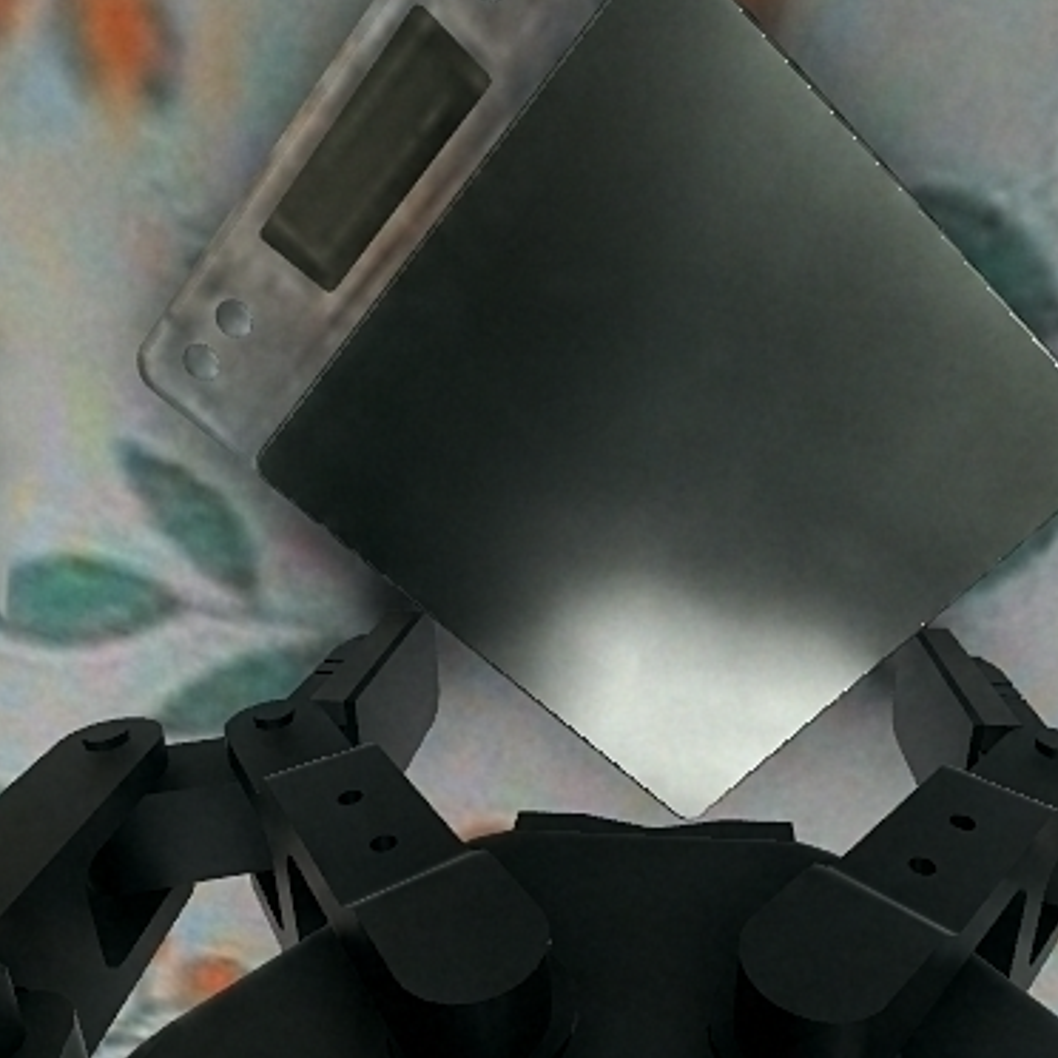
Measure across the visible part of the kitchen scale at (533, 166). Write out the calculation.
True size ≈ 12.4 cm
Edge pixels: (317, 82), (955, 600)
Apparent size = √((955 − 317)² + (600 − 82)²) = 822 px
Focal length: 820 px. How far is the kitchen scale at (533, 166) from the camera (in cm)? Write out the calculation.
Depth = focal length × true size / apparent size = 820 × 12.4 / 822 = 12.4 cm
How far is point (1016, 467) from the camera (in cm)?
12.5
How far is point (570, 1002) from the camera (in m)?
0.066
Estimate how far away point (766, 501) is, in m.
0.129
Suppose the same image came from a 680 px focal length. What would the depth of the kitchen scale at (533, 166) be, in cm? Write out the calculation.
Depth = focal length × true size / apparent size = 680 × 12.4 / 822 = 10.3 cm
